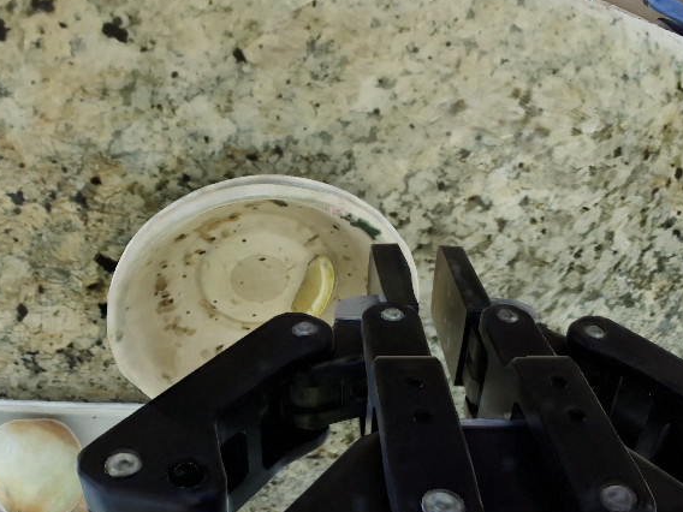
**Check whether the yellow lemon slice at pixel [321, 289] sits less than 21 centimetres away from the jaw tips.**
No

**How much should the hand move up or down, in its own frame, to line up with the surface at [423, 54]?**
Up 3.7 centimetres

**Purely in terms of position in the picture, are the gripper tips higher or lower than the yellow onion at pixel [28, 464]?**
Higher

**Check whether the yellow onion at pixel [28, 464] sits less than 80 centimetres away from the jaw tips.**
Yes

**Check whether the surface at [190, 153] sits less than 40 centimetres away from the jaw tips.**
Yes

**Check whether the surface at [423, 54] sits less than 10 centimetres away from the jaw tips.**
No

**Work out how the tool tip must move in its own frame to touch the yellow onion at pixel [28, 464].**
Left 24.8 centimetres, then down 24.6 centimetres, then forward 17.9 centimetres

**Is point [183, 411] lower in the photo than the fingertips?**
Yes

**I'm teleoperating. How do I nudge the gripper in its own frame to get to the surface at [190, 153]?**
Left 10.5 centimetres, then down 2.7 centimetres, then forward 24.1 centimetres

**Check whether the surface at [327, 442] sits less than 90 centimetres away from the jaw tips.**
Yes

